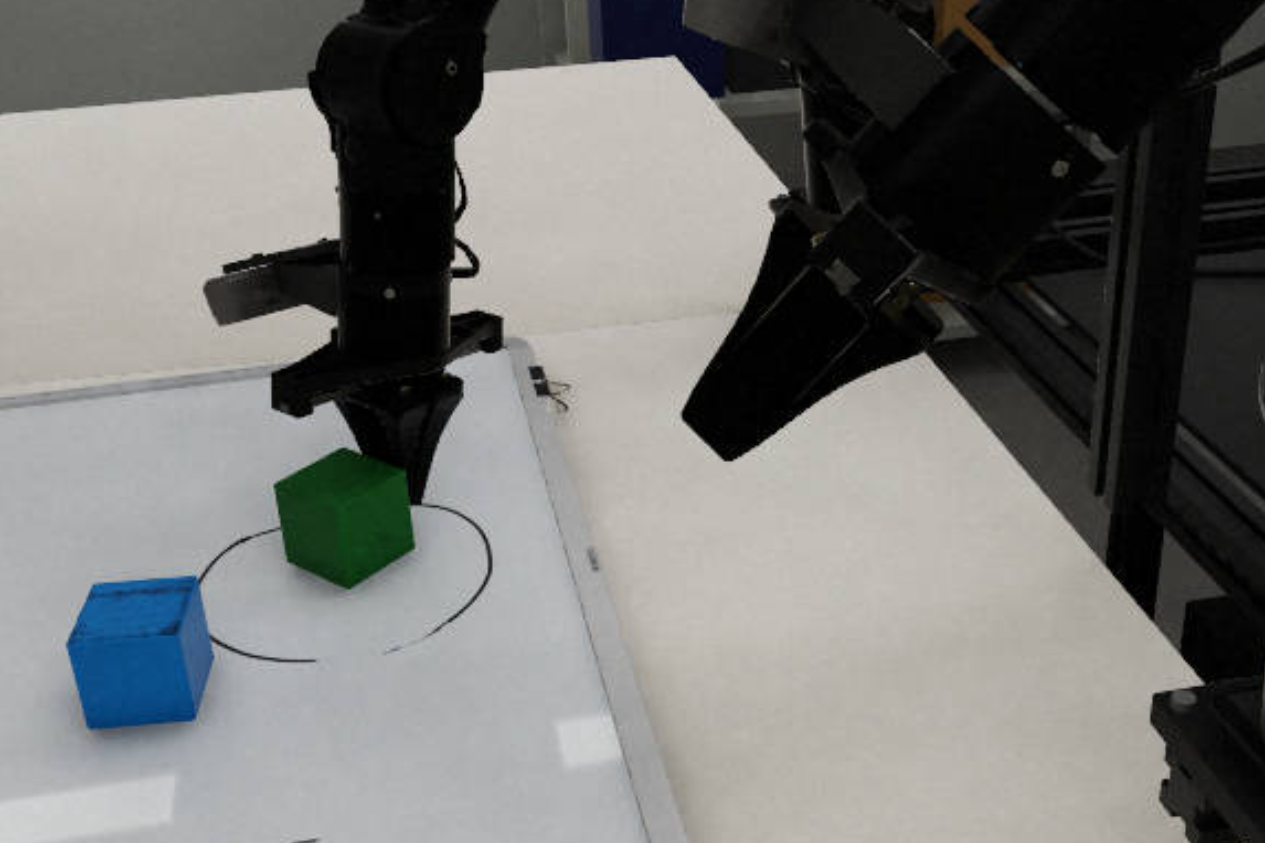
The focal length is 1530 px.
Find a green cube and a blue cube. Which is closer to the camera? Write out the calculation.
Green cube: pixel (363, 521), depth ~ 77.4 cm
Blue cube: pixel (115, 671), depth ~ 67.1 cm
Depths: 67.1 < 77.4
Closer: blue cube
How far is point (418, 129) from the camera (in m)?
0.718
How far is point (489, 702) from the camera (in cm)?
69.5
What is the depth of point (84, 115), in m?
1.639
